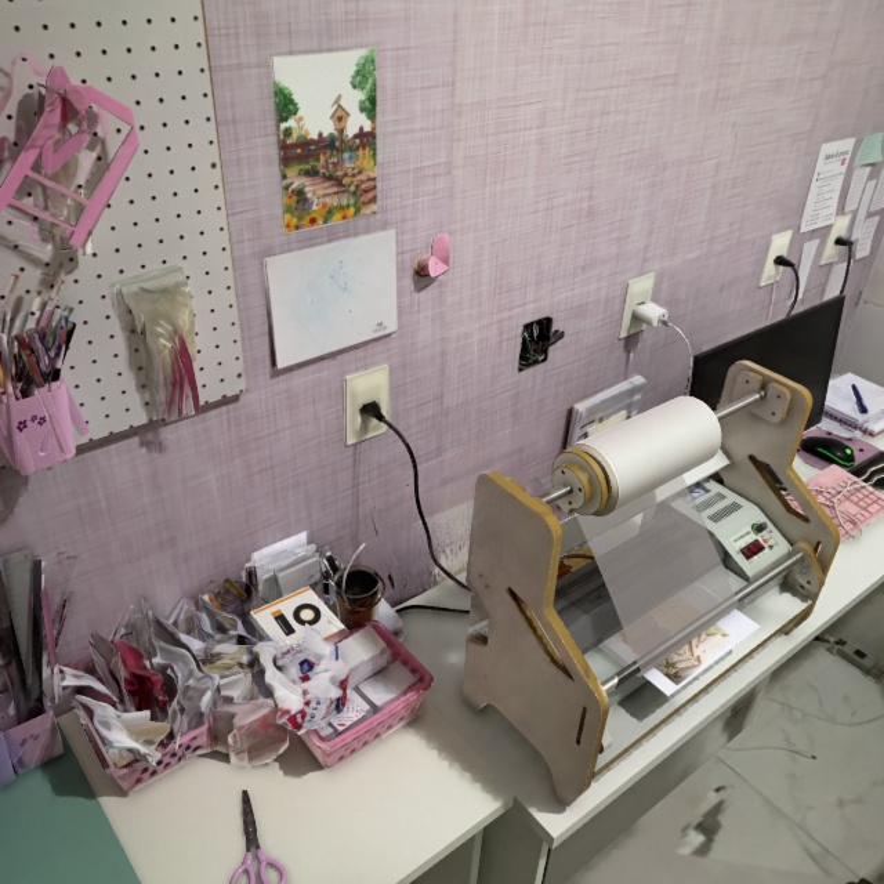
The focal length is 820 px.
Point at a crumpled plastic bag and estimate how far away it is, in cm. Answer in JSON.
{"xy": [314, 705], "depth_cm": 110.2}
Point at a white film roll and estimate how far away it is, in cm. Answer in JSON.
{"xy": [636, 492], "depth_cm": 104.6}
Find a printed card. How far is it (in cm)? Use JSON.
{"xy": [736, 623], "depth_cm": 118.5}
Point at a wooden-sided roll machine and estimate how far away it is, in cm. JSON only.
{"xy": [499, 674], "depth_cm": 114.2}
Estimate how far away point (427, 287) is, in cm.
126.6
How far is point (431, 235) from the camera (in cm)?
122.4
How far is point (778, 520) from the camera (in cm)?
132.5
